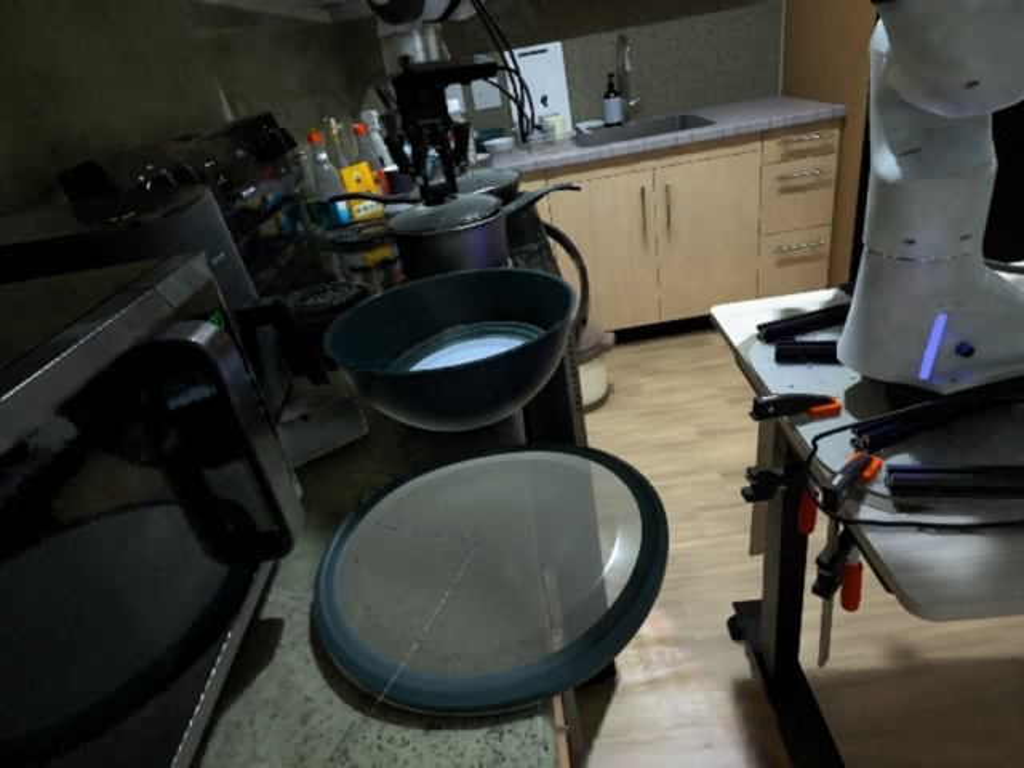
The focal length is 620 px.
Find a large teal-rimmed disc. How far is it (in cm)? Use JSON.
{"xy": [565, 568], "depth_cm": 48.2}
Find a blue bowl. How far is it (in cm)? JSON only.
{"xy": [357, 343], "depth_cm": 78.2}
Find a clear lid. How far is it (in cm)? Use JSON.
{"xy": [440, 220], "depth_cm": 92.0}
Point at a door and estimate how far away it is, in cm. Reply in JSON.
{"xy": [696, 282], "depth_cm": 257.3}
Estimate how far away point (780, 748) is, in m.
1.183
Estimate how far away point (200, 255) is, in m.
0.503
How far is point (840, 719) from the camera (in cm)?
121.1
